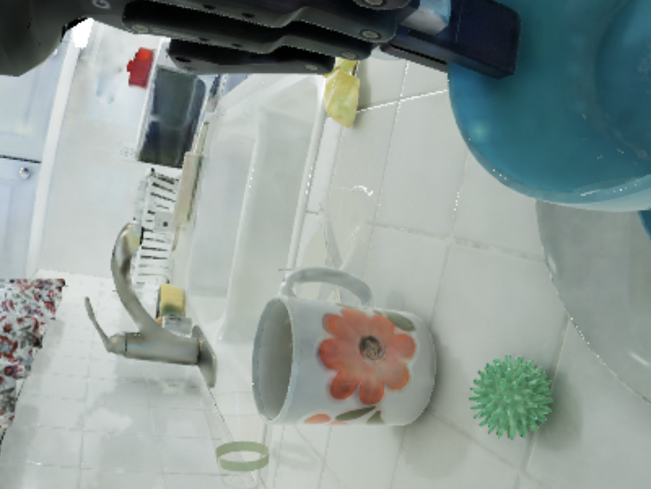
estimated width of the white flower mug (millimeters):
124
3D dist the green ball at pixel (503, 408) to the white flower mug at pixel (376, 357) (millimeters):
100
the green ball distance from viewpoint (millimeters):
234
